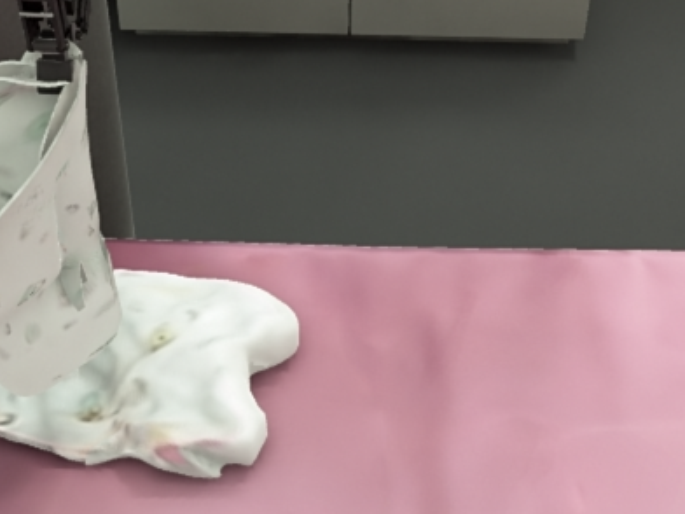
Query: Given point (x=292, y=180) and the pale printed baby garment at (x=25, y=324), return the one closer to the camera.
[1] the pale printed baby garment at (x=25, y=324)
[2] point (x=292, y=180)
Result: 1
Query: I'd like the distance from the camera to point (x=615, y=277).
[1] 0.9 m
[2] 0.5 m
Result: 1
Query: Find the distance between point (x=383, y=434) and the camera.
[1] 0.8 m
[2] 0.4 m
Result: 1
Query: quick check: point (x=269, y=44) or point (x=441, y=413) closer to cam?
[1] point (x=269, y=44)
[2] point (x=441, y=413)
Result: 2
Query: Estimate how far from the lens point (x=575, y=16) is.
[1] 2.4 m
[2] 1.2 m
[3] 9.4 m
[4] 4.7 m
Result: 1
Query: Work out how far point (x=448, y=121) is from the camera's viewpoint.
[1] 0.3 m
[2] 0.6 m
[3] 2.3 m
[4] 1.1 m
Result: 3
